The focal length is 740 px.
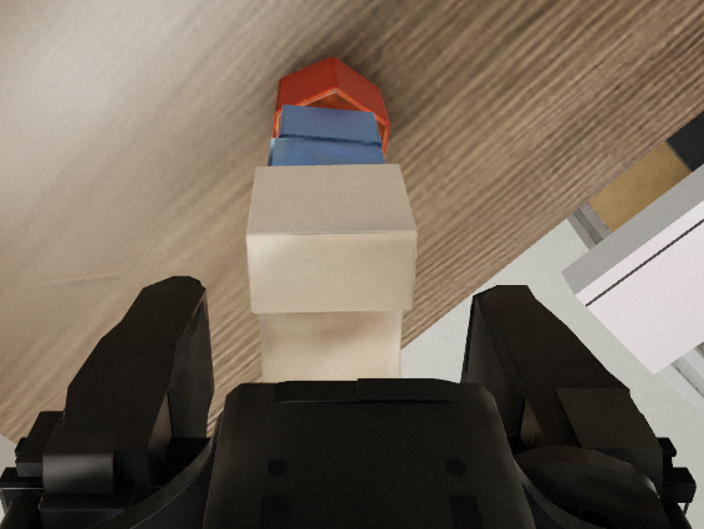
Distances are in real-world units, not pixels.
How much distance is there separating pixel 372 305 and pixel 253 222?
25 mm

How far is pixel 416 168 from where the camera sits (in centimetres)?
28.4

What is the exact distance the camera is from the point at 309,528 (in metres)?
0.061

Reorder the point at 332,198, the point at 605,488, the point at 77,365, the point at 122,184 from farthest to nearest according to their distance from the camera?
1. the point at 77,365
2. the point at 122,184
3. the point at 332,198
4. the point at 605,488

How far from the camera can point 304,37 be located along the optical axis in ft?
0.843

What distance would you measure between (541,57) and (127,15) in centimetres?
14.7

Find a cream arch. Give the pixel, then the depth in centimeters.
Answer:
(337, 281), 12.5 centimeters

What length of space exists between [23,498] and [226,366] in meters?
0.222

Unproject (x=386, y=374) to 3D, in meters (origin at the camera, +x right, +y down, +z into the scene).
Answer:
(0.007, 0.022, 0.151)

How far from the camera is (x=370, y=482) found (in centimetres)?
6.6

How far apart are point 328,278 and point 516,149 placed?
0.177 metres

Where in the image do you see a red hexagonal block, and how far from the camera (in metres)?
(321, 91), 0.227 metres

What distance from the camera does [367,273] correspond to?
0.125 m

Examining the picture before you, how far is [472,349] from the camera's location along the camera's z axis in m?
0.144

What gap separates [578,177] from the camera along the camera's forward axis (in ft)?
0.948

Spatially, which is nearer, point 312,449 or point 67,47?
point 312,449

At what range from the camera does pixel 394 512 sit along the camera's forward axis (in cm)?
6.3

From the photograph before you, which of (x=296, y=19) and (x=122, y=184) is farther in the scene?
(x=122, y=184)

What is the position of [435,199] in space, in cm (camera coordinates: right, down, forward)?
(3.3, -2.5, 29.0)
